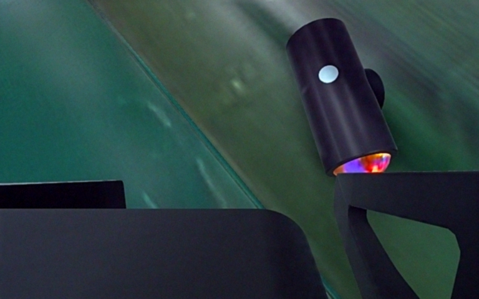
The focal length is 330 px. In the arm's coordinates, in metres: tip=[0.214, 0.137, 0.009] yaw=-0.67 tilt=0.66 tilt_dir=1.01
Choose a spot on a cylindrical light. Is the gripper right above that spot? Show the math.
Cylindrical light: pixel (318, 67)
Spot straight below the gripper: (247, 231)
Offset right in the image ≈ 0.048 m
Offset up in the image ≈ 0.094 m
Image right, in the arm's axes = (cos(yaw), sin(yaw)) = (cos(-0.67), sin(-0.67)) = (0.784, -0.621)
Image up, in the arm's axes = (-sin(yaw), cos(yaw)) = (0.621, 0.784)
Move = offset right · image right + offset up · image up = 0.048 · (0.784, -0.621) + 0.094 · (0.621, 0.784) = (0.096, 0.044) m
Goal = tip + move = (0.214, 0.137) + (0.096, 0.044) = (0.310, 0.181) m
Length of the move = √(0.096² + 0.044²) = 0.106 m
Lined up (within 0.02 m)? 0.106 ≥ 0.02, so no
